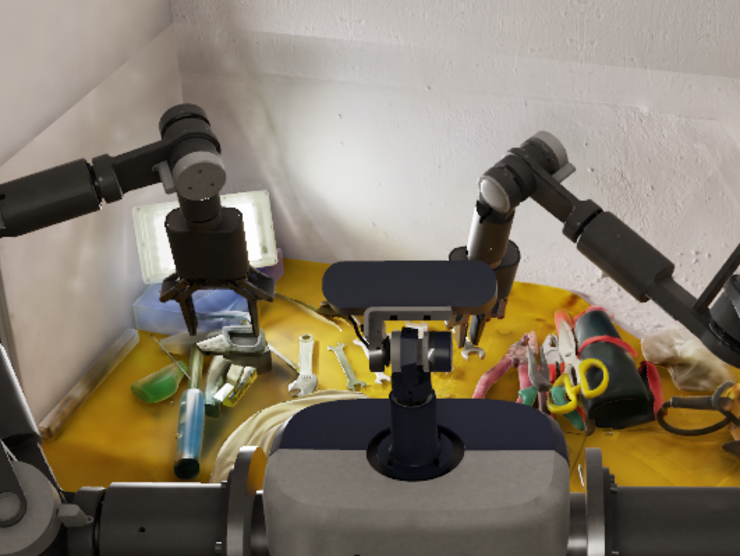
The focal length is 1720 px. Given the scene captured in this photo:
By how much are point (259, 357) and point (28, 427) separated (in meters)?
0.573

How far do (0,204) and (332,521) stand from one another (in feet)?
1.818

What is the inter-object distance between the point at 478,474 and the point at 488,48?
0.856m

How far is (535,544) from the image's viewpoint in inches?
60.48

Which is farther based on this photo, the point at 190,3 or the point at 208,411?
the point at 190,3

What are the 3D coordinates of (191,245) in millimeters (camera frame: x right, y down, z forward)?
(-208, -37, 2004)

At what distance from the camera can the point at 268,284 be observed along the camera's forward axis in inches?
81.97

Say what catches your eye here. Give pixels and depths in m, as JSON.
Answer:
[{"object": "green-handled pliers", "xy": [556, 392], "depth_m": 2.213}, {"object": "yellow handled scissors", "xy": [566, 346], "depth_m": 2.310}]

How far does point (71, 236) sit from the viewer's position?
2.256m

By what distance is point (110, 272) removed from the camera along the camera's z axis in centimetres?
236.7

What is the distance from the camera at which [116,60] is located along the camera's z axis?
2306 mm

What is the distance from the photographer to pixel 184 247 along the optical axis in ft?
6.584

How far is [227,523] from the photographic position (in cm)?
158.5

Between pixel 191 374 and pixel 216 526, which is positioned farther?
pixel 191 374

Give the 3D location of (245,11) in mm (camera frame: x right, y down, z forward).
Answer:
(-171, -367, 2377)

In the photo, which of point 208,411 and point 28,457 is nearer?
point 28,457

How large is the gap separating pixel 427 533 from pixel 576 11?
903mm

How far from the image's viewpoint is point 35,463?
1.776 m
